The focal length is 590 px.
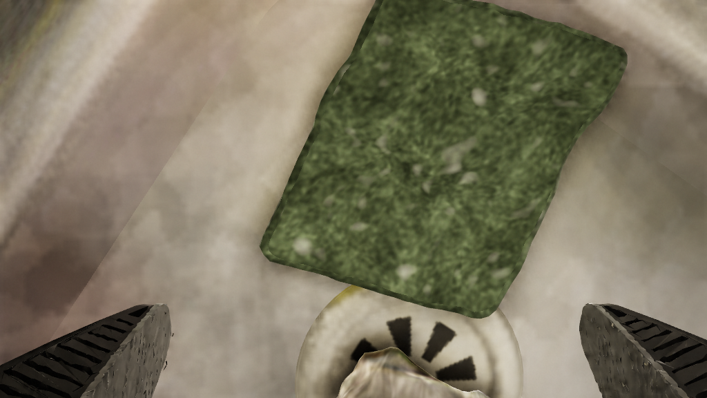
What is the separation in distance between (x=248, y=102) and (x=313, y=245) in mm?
56

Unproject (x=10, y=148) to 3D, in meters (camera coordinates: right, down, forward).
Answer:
(-0.107, -0.016, 0.183)

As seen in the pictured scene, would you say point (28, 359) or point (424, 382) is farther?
point (424, 382)

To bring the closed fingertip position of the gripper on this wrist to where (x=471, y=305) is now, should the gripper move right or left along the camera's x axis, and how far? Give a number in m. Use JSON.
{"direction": "right", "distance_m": 0.030}

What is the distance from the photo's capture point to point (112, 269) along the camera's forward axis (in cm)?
19.3

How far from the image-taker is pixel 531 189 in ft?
0.582

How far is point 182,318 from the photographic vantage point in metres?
0.195

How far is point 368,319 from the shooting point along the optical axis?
200mm

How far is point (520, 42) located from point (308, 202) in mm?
79

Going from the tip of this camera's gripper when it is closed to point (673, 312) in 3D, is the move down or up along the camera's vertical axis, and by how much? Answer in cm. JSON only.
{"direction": "down", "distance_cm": 2.2}

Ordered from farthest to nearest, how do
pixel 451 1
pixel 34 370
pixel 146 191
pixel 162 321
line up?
pixel 146 191, pixel 451 1, pixel 162 321, pixel 34 370

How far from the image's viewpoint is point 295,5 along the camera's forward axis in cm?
19.4

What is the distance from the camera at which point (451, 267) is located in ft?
0.575

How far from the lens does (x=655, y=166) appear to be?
20.7 cm

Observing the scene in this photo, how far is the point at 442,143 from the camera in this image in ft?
0.580

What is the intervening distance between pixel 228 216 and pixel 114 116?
0.049 meters

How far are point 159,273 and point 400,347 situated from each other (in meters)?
0.085

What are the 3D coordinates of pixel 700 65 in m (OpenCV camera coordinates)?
(0.121, -0.046, 0.204)

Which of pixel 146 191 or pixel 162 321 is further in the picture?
pixel 146 191

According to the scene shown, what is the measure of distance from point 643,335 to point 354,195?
0.087m

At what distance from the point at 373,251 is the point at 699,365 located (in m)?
0.091

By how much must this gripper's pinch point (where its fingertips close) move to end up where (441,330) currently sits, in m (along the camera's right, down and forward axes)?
(0.025, 0.027, 0.055)

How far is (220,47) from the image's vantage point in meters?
0.192

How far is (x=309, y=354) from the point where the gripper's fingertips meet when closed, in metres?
0.064

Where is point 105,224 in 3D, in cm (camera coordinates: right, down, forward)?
(-8.1, 0.8, 19.2)

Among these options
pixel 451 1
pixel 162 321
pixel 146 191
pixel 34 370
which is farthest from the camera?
pixel 146 191

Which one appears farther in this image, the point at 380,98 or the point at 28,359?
the point at 380,98
